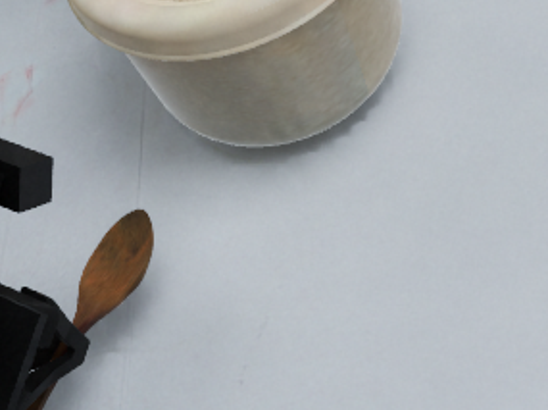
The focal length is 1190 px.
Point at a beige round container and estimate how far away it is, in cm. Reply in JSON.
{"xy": [204, 60], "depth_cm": 67.7}
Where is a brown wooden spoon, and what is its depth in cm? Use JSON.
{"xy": [108, 276], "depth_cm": 70.1}
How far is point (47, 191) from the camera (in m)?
0.59
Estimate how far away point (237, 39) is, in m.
0.65
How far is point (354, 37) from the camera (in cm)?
71.2
